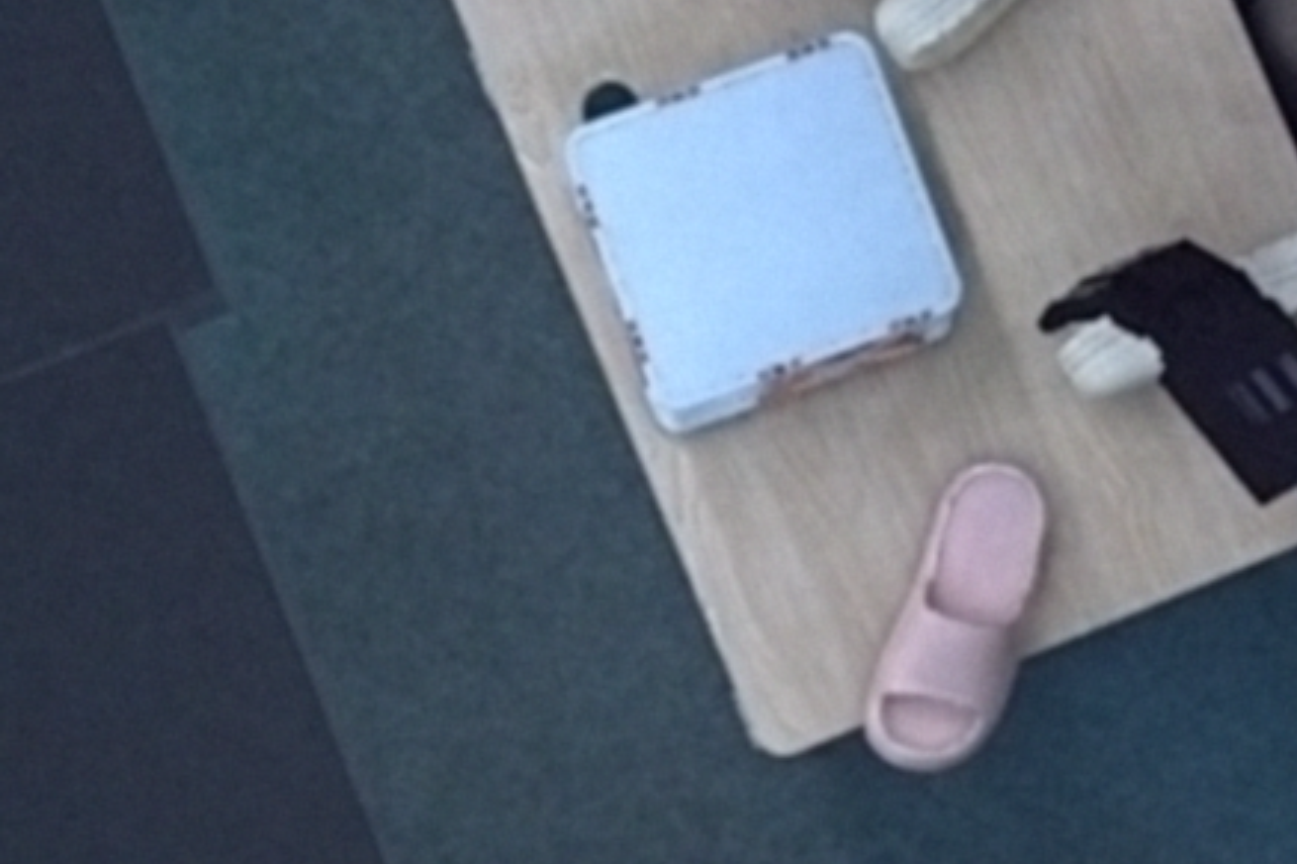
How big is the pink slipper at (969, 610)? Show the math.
Physical size ~ 26.1 cm
Edge pixels: (909, 768), (1022, 472)
Size in pixels = sqrt((1022 - 909)**2 + (768 - 472)**2) = 317 px
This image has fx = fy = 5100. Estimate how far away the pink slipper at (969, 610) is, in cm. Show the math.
Distance = focal length * physical size / size in pixels = 5100 * 26.1 / 317 = 419.9 cm
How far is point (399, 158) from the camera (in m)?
4.876
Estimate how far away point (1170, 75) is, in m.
4.265
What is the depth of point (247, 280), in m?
4.854
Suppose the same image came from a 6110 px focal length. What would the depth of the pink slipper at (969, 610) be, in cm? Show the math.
Distance = focal length * physical size / size in pixels = 6110 * 26.1 / 317 = 503.1 cm
